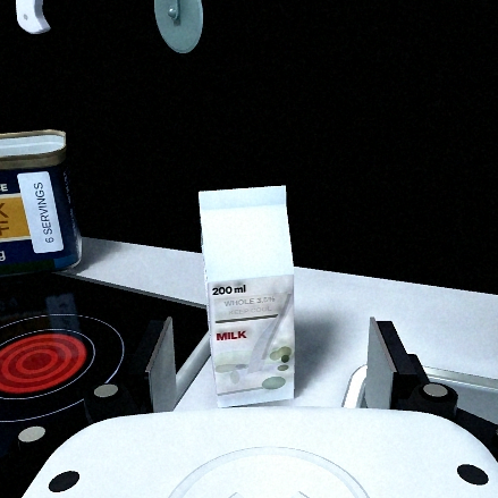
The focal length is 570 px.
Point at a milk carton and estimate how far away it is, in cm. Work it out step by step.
Pixel: (262, 346)
Endpoints: (206, 300), (293, 292)
Size in the image = sqrt((293 - 206)^2 + (300 - 292)^2) = 87 px
Actual size: about 3.8 cm
Depth = focal length * actual size / size in the image = 570 * 3.8 / 87 = 24.9 cm
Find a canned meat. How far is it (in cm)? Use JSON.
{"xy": [28, 219], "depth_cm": 36.5}
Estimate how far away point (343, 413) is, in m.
0.130
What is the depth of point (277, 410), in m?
0.131
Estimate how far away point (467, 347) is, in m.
0.319
